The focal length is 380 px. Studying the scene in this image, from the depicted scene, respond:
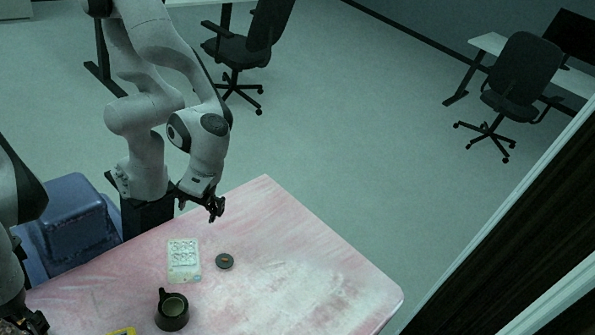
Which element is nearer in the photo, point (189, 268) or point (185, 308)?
point (185, 308)

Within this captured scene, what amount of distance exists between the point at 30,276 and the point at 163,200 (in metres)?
0.577

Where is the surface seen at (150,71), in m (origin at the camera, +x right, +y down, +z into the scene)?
(-0.432, -0.280, 1.113)

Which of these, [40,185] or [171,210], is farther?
[171,210]

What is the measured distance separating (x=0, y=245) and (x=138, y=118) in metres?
0.589

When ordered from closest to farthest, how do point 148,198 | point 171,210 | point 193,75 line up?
point 193,75, point 148,198, point 171,210

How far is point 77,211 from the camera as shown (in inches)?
47.42

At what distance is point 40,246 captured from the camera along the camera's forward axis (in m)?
1.218

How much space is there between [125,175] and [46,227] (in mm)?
279

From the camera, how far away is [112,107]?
1.067 metres

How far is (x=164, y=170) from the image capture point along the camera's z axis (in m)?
1.339

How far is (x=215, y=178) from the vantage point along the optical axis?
3.180 ft

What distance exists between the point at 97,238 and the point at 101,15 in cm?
75.5

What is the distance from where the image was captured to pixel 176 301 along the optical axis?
1085 mm

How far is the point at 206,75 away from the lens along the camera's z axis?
100.9 cm

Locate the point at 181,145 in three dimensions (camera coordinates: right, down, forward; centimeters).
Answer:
(-28.9, -5.3, 93.5)

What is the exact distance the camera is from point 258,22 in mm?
2668
